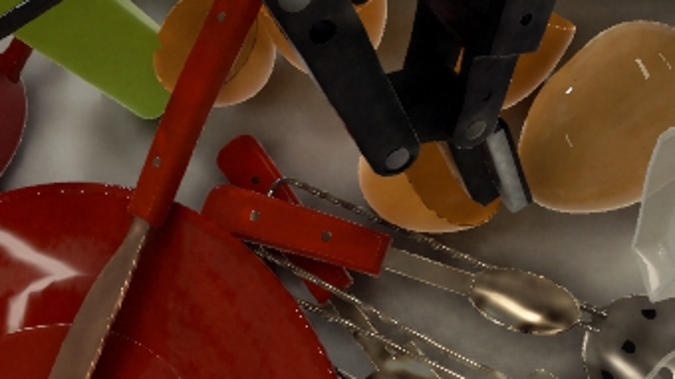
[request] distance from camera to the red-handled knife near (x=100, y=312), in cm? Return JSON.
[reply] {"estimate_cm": 25.4}
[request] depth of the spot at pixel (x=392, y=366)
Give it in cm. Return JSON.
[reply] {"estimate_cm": 22.6}
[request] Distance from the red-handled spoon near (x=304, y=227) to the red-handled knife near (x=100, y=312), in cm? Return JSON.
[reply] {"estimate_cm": 7.6}
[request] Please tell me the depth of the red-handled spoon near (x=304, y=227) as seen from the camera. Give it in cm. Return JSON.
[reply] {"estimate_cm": 23.8}
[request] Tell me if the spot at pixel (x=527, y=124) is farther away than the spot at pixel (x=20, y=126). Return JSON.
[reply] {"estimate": false}
